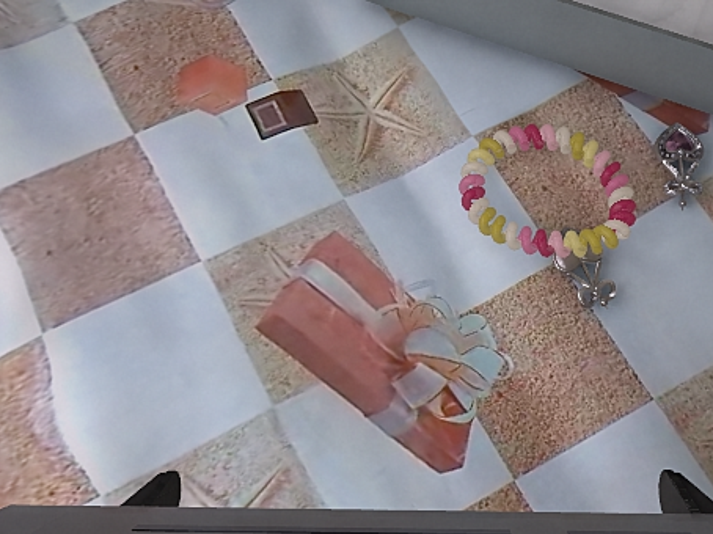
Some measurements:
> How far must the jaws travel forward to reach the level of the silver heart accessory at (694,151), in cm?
Approx. 19.7 cm.
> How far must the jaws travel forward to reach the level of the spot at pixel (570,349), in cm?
Approx. 14.2 cm.
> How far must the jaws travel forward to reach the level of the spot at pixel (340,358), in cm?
Approx. 13.4 cm.
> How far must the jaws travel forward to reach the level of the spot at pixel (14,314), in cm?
Approx. 14.0 cm.
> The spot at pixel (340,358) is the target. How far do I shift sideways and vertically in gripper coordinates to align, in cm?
Aligning the claw with the spot at pixel (340,358) in the gripper frame takes 3.2 cm left and 5.0 cm down.
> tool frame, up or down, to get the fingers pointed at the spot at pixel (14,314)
For pointing at the spot at pixel (14,314), the required vertical shift in the gripper frame is down.
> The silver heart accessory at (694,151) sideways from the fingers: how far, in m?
For the silver heart accessory at (694,151): 0.115 m right.
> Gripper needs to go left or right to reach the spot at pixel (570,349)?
Going by the photo, right.
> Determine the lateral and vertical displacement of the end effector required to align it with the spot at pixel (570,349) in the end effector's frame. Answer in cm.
The sideways and vertical offset from the gripper's axis to the spot at pixel (570,349) is 5.9 cm right and 5.0 cm down.
